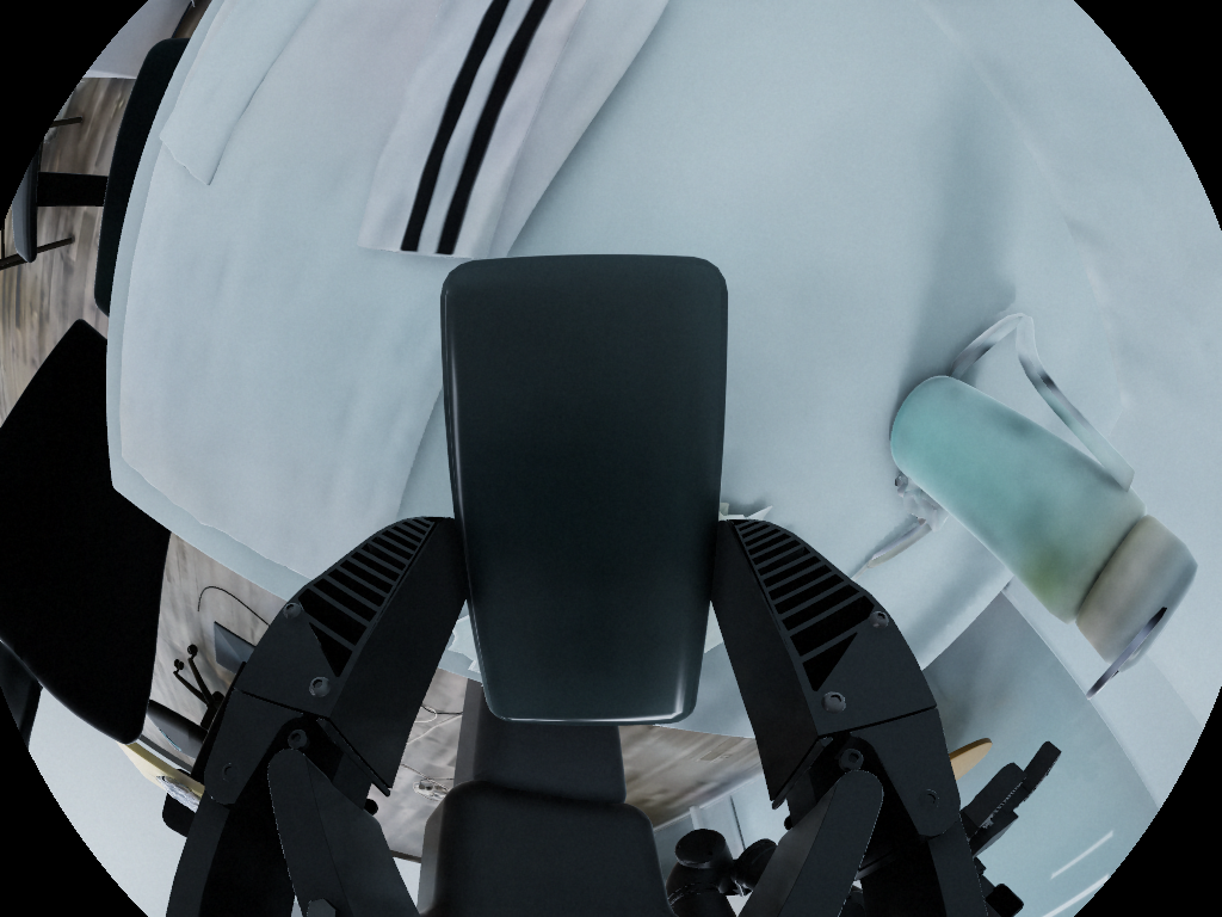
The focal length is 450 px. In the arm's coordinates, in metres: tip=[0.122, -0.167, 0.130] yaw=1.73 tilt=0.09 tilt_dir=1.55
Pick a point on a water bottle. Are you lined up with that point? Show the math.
Water bottle: at (968, 459)
Where the gripper would land: (576, 380)
Gap right in the picture ~ 0.211 m
Gap up in the picture ~ -0.018 m
Picture right, in the arm's axes = (cos(yaw), sin(yaw)) = (cos(1.73), sin(1.73)) = (-0.159, 0.987)
Picture up, in the arm's axes = (-sin(yaw), cos(yaw)) = (-0.987, -0.159)
Move = gap right * picture right + gap up * picture up = 0.211 * (-0.159, 0.987) + (-0.018) * (-0.987, -0.159) = (-0.016, 0.211) m
Target = tip + move = (0.122, -0.167) + (-0.016, 0.211) = (0.106, 0.044) m
Length of the move = sqrt((-0.016)**2 + 0.211**2) = 0.212 m
Lined up (within 0.02 m)? 0.212 >= 0.02, so no
